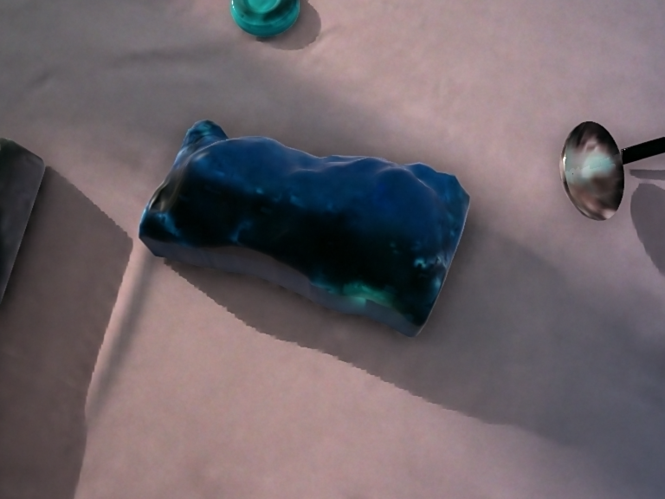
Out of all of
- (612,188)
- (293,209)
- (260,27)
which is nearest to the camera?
(293,209)

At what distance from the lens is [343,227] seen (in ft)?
0.440

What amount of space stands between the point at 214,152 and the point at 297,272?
4.8cm

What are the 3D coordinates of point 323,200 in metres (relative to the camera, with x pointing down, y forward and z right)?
(-0.015, 0.136, -0.003)

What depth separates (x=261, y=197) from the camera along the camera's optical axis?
13.9 cm

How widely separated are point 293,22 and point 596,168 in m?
0.139

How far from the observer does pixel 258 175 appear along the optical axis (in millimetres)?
140

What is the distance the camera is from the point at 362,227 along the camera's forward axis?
0.135 meters

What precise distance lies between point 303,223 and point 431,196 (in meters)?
0.042

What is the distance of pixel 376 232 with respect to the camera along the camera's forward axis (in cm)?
13.5

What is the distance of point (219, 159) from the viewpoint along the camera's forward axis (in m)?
0.143

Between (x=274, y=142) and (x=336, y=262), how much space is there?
0.167 feet

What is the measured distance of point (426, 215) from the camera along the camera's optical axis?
0.137 metres

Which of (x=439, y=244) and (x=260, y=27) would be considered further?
(x=260, y=27)

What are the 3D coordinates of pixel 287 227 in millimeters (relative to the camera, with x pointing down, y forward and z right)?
(-7, 138, -14)

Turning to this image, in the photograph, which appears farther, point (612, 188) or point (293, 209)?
point (612, 188)

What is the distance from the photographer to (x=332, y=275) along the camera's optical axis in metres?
0.140
